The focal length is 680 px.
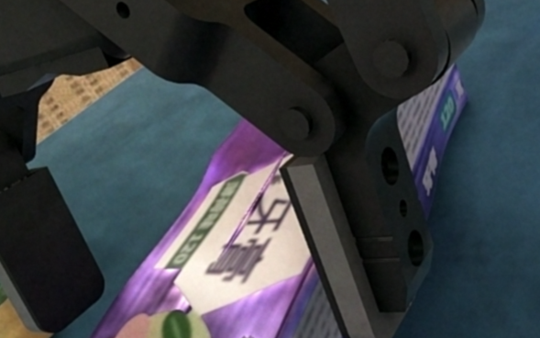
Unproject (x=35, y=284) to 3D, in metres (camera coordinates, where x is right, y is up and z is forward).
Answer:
(-0.057, -0.028, 0.169)

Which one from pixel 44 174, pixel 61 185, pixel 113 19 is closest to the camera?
pixel 113 19

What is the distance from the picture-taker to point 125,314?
167 mm

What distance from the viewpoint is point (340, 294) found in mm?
114

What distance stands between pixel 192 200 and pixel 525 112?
11.6cm

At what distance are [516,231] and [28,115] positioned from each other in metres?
0.131

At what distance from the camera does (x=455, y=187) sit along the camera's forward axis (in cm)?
21.0

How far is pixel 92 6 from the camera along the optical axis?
0.105m

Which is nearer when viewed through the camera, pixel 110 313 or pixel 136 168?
pixel 110 313

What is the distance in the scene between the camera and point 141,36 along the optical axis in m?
0.103

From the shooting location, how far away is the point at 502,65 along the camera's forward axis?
25.3 cm

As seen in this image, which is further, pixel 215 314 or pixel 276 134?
pixel 215 314

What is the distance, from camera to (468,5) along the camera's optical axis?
9.8 centimetres

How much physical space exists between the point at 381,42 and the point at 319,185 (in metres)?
0.027

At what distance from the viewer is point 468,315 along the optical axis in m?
0.169

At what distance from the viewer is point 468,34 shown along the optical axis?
96mm

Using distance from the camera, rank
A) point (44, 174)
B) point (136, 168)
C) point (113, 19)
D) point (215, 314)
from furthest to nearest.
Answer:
point (136, 168)
point (44, 174)
point (215, 314)
point (113, 19)

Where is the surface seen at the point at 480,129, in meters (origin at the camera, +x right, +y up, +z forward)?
(0.073, 0.014, 0.228)

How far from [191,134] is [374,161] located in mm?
232

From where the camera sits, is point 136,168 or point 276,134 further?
point 136,168

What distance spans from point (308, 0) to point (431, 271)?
0.100 meters

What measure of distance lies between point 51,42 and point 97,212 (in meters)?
0.198

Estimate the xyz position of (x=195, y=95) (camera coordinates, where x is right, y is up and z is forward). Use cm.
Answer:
(-3.9, 3.9, 36.8)
